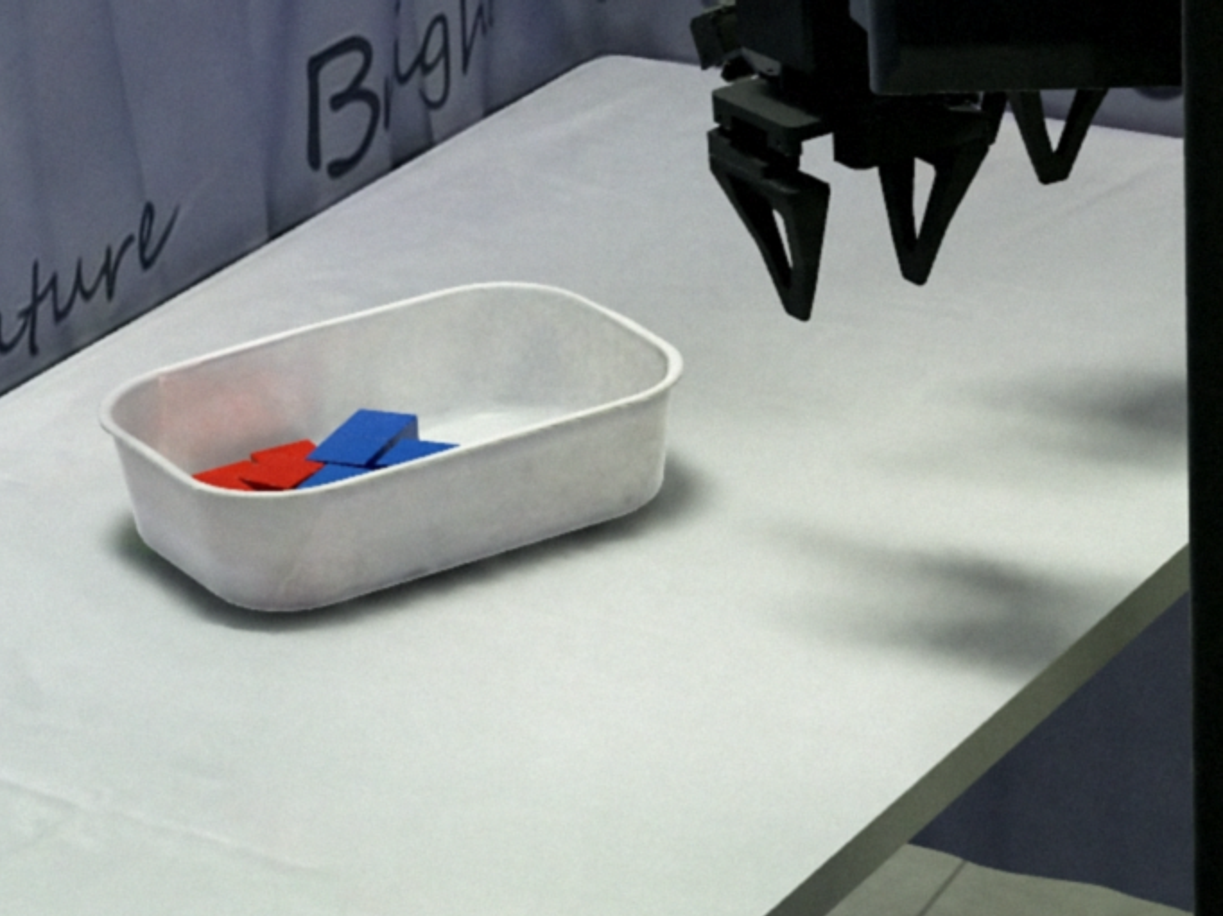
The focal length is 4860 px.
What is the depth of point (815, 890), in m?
1.980
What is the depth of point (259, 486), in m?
2.290
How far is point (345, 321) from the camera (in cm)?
238.8
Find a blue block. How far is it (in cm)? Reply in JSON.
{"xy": [368, 425], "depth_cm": 234.3}
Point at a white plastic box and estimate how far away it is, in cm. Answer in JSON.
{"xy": [483, 364], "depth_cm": 242.6}
